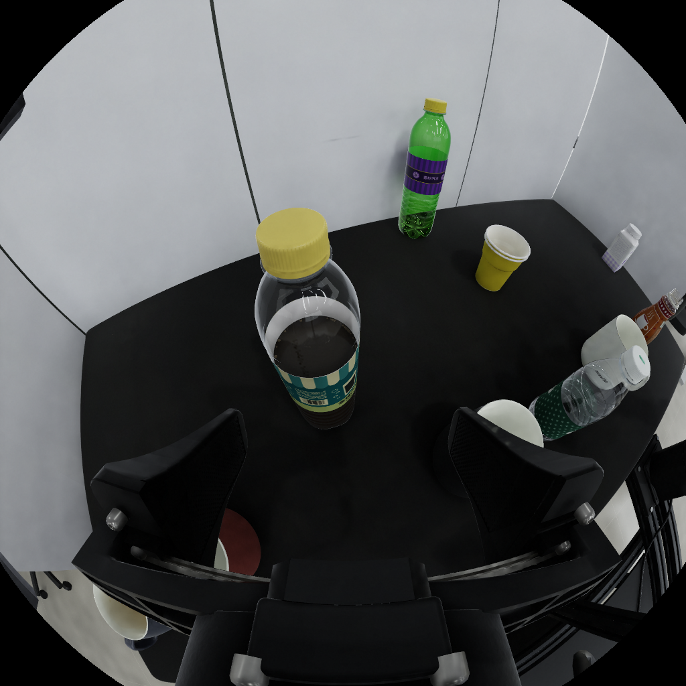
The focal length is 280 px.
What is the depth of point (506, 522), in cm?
6.6
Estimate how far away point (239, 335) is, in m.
0.37
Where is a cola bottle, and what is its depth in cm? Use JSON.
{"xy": [311, 309], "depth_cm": 12.6}
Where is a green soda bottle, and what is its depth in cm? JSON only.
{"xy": [435, 136], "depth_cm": 29.0}
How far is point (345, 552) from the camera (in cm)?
23.4
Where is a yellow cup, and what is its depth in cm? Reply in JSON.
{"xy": [516, 247], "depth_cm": 35.9}
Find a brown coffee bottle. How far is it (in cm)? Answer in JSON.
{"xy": [653, 318], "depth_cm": 25.4}
